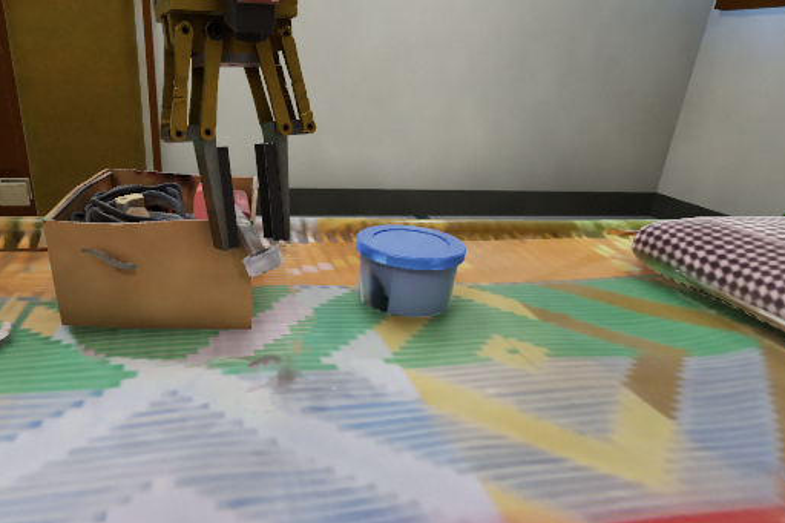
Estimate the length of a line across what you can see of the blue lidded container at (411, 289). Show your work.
Actual size ≈ 8.6 cm
Opposite edges: (357, 283), (452, 294)
Size in the image = √((452 − 357)² + (294 − 283)²) = 96 px
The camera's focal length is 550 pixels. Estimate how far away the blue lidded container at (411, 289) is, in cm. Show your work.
Distance = focal length × actual size ÷ size in the image = 550 × 8.6 ÷ 96 = 49.3 cm
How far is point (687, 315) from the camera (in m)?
0.542
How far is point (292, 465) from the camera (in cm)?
30.5
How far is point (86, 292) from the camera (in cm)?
41.3
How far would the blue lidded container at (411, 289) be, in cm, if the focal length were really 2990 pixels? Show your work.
Distance = focal length × actual size ÷ size in the image = 2990 × 8.6 ÷ 96 = 267.9 cm
